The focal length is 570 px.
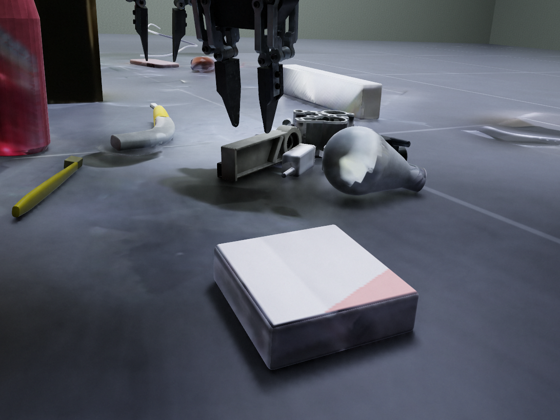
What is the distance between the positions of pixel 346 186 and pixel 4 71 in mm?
323

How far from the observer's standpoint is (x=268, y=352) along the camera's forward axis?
0.235 m

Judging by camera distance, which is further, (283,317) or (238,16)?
(238,16)

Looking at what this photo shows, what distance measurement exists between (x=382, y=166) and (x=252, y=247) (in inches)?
7.04

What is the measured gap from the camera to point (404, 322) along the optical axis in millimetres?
266

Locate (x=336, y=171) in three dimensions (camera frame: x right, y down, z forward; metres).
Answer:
(0.045, -0.030, 0.448)

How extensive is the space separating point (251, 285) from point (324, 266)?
1.70 inches

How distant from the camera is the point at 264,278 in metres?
0.270

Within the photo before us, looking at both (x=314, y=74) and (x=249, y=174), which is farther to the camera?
(x=314, y=74)

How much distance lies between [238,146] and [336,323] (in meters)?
0.270

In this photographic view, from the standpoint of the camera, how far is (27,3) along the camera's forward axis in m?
0.512

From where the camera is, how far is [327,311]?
0.243 meters

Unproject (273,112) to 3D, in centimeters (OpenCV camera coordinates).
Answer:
(-0.6, -8.5, 49.3)

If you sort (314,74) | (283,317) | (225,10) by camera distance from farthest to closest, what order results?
(314,74), (225,10), (283,317)

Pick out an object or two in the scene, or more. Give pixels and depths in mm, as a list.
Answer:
- flat pinkish slab (161,63): 1353 mm
- small white carton (291,286): 264 mm
- bent grey tube (160,120): 652 mm
- glass bulb (367,160): 439 mm
- slim white charger (306,152): 522 mm

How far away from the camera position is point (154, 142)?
60.0 cm

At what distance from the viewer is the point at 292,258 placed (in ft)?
0.964

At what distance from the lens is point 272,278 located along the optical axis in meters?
0.271
